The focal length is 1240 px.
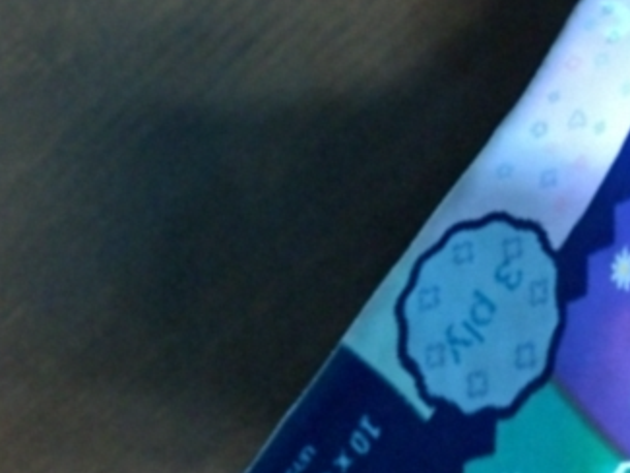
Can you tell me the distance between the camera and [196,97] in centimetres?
26.8

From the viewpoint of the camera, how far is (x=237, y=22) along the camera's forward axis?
0.267 meters

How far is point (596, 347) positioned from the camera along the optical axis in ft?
0.565

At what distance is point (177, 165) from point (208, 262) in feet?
0.075

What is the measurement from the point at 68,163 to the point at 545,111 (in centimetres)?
13.1

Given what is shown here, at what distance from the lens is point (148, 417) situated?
0.263 m

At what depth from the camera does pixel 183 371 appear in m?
0.262

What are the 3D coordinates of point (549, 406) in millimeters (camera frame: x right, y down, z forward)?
(32, 23, 174)

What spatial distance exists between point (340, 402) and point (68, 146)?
11.7 cm

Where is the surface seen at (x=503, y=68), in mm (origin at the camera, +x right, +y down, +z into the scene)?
(37, -33, 247)

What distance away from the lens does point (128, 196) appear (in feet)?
0.889

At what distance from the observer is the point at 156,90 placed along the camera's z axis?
272mm

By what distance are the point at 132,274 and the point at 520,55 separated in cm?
9.4

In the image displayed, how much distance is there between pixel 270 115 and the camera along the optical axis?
0.860 feet

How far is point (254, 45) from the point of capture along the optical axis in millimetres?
265

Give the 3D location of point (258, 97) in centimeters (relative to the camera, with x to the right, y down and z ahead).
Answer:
(-1.2, -3.0, 26.3)
